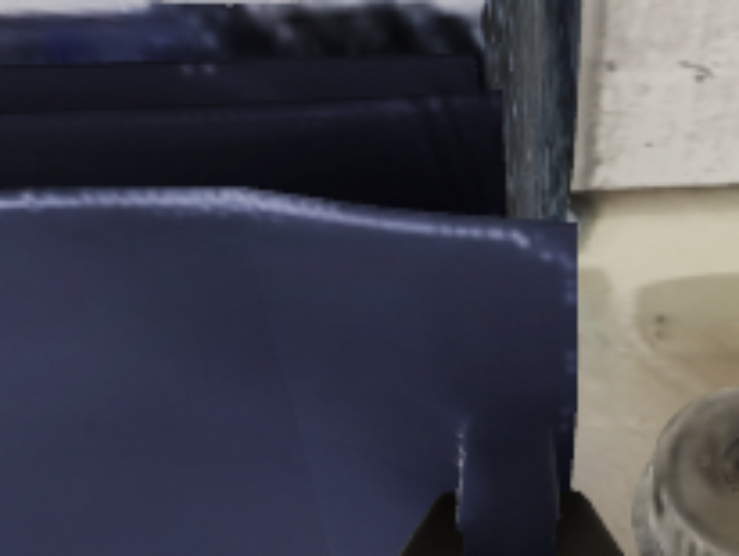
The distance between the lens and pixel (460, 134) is 4 inches.
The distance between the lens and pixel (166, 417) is 5 inches.
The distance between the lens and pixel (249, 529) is 5 inches.
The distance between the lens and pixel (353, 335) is 4 inches.
